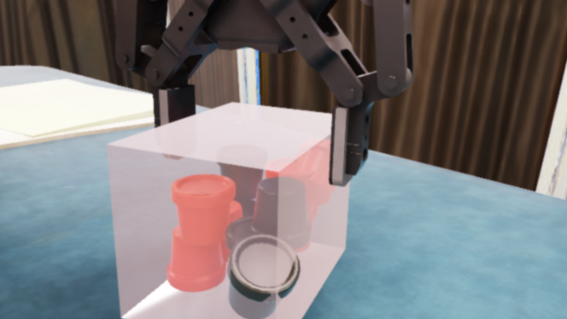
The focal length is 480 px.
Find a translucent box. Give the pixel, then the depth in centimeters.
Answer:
(212,248), 19.9 centimeters

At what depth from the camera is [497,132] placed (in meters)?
0.73

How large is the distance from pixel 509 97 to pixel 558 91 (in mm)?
68

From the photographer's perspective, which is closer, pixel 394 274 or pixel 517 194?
pixel 394 274

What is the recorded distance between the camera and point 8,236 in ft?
1.02

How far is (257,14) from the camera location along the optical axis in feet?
0.70

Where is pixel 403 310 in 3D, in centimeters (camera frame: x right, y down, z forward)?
(6.1, 7.6, 23.9)

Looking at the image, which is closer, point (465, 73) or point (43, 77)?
point (465, 73)

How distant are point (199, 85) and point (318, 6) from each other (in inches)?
38.99

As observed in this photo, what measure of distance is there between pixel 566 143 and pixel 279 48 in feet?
2.04

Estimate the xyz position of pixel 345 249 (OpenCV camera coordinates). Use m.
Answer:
(0.039, 0.056, 0.299)

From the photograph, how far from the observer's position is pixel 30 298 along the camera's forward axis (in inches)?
9.79

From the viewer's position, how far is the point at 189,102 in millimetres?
261

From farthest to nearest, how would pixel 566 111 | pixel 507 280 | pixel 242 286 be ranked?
pixel 566 111
pixel 507 280
pixel 242 286

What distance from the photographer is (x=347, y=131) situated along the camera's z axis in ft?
0.70

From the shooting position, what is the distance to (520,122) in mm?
707

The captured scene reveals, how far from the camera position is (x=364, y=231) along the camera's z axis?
324mm

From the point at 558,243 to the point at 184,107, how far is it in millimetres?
257
